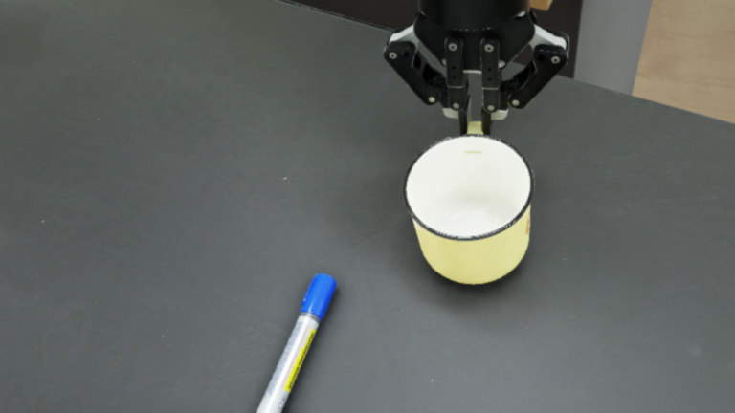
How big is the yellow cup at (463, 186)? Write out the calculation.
True size ≈ 11.3 cm
Endpoints: (438, 141), (510, 270)
Size in the image = √((510 - 438)² + (270 - 141)²) = 148 px
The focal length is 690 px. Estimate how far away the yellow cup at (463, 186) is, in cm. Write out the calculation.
Depth = focal length · true size / size in the image = 690 · 11.3 / 148 = 52.7 cm
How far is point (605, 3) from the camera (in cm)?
92.4
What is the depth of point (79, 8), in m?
0.854
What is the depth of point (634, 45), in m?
1.337
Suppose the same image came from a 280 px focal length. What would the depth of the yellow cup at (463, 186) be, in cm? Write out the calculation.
Depth = focal length · true size / size in the image = 280 · 11.3 / 148 = 21.4 cm
